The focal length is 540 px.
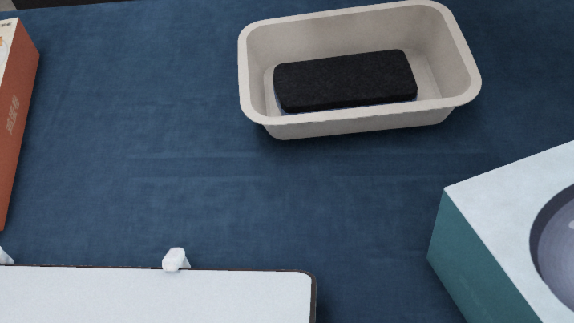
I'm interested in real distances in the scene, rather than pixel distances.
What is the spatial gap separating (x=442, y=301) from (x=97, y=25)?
1.456 feet

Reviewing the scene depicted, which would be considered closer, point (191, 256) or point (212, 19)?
point (191, 256)

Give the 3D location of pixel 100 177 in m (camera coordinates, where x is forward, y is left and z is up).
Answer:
(0.456, 0.162, -0.015)

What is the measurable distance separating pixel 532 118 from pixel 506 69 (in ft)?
0.182

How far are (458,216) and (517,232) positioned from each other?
0.029 meters

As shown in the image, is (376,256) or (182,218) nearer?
(376,256)

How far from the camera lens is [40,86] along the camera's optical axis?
1.738 ft

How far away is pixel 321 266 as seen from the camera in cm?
39.8

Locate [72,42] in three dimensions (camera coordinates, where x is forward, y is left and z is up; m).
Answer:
(0.567, 0.237, 0.131)

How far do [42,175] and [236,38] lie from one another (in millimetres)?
233

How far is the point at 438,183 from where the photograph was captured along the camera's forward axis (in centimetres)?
43.2

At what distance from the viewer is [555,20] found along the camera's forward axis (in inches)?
20.66

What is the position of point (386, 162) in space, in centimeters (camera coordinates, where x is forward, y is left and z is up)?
(44.6, -7.6, 0.0)

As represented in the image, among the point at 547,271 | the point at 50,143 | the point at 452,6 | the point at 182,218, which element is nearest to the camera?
the point at 547,271

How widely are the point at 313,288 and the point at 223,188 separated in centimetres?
13.2

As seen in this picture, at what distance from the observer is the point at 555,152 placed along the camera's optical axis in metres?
0.335

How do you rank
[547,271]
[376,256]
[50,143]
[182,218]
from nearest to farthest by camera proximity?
[547,271] → [376,256] → [182,218] → [50,143]

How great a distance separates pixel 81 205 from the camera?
44.0 cm

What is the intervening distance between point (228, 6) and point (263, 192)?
24.4cm

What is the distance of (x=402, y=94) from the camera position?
1.482ft

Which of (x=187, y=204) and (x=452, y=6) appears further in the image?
(x=452, y=6)

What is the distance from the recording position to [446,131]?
0.460 meters

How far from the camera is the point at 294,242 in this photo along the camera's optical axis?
0.410m
